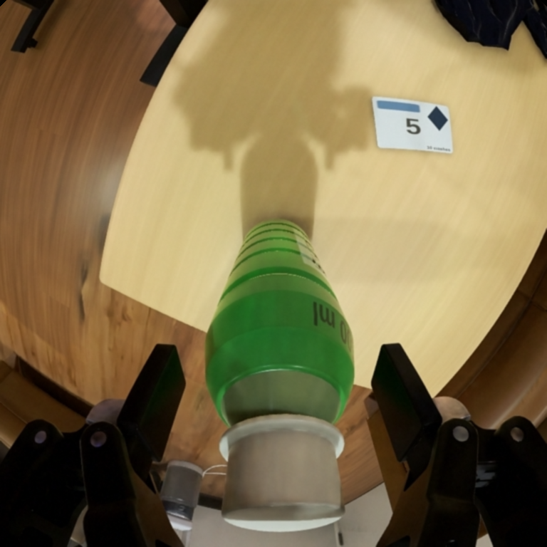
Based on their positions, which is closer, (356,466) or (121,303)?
(121,303)

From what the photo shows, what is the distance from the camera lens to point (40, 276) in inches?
28.83

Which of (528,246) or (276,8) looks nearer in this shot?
(276,8)

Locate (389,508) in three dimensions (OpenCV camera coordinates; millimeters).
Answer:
(756, 1528, 1102)

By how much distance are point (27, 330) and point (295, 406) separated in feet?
4.65

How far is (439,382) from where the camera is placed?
0.32 metres

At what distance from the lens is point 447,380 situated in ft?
1.04

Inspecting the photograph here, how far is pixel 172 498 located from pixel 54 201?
1423mm

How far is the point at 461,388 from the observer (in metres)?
0.54

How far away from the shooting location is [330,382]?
0.07m

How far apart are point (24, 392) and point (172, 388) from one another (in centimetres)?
149.3

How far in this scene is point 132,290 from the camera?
257 millimetres

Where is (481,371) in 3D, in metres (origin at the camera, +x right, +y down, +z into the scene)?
(0.531, 0.250, 0.492)

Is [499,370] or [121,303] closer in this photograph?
[499,370]

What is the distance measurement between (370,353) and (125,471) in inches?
11.59

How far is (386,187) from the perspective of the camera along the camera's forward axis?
0.715ft

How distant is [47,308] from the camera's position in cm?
78.5
